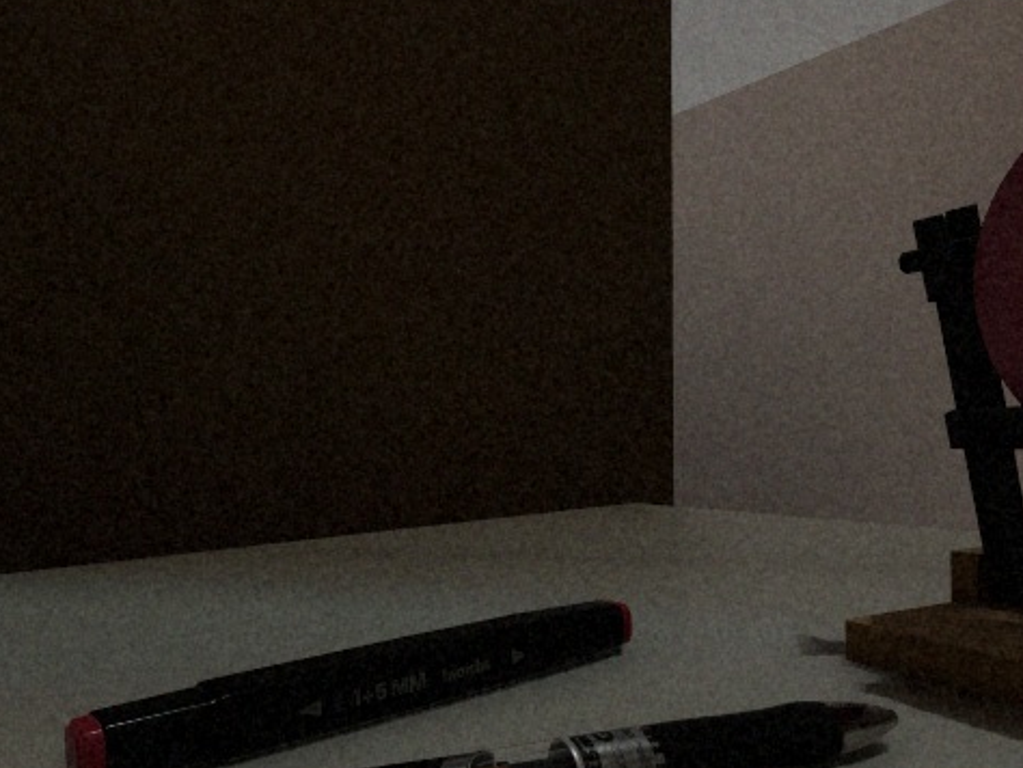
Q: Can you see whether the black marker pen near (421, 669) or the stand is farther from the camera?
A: the stand
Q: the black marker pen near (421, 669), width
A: 1.7 cm
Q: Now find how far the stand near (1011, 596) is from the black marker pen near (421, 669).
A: 16.6 cm
